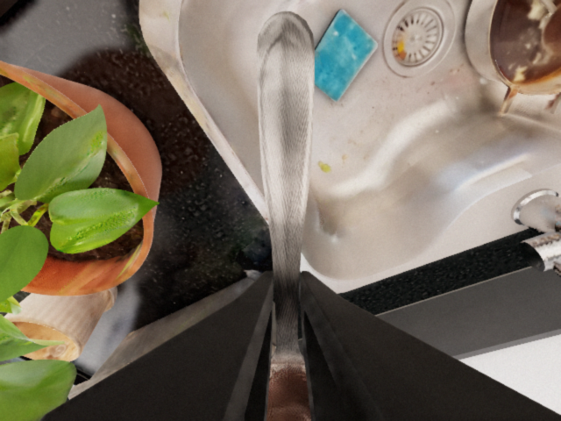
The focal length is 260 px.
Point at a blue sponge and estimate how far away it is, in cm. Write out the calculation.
Location: (337, 52)
Edge pixels: (319, 40), (360, 70)
Size in pixels = √((360 - 319)² + (70 - 40)²) = 51 px
True size ≈ 8.2 cm
Depth = focal length × true size / size in pixels = 260 × 8.2 / 51 = 41.8 cm
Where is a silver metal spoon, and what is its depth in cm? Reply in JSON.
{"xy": [293, 133], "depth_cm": 8.2}
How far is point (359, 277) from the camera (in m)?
0.405
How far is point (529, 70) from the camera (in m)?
0.413
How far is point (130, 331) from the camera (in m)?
0.473
